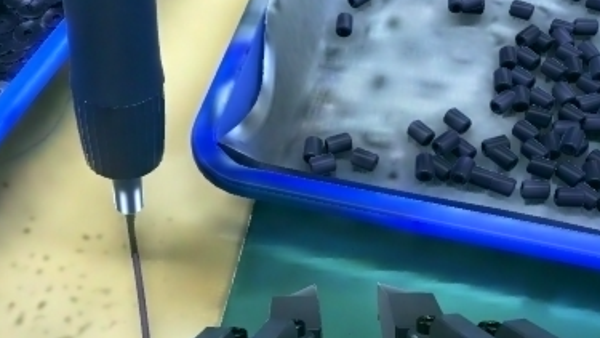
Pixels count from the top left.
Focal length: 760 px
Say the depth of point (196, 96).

approx. 36.5cm

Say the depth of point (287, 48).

approx. 35.8cm

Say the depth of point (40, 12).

approx. 39.4cm

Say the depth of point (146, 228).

approx. 32.0cm

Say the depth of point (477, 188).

approx. 32.3cm

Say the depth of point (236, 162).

approx. 31.2cm

